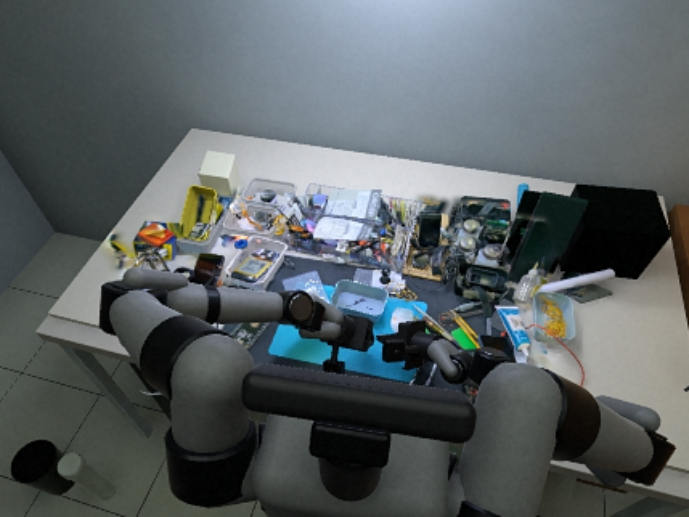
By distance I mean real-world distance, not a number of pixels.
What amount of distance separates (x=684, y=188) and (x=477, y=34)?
0.769 metres

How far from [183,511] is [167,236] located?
38.83 inches

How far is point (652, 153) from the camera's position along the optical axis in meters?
1.429

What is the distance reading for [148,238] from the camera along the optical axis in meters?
1.258

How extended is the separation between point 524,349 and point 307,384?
33.54 inches

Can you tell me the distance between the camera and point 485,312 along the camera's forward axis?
3.757 feet

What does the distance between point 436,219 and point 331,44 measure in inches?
23.92

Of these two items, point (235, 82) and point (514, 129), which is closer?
point (514, 129)

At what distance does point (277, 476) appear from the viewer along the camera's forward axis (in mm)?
428

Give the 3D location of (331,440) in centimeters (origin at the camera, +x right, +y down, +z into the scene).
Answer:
(-1.0, 13.6, 32.9)

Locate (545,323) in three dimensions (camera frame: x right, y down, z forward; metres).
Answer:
(0.487, 0.170, 1.161)

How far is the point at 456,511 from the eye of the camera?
43.3 centimetres

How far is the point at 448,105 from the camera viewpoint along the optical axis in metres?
1.478

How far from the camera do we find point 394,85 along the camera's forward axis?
147.9 centimetres

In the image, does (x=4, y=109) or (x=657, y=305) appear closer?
(x=657, y=305)

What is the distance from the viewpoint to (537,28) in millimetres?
1289

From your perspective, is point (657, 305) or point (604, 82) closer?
point (657, 305)
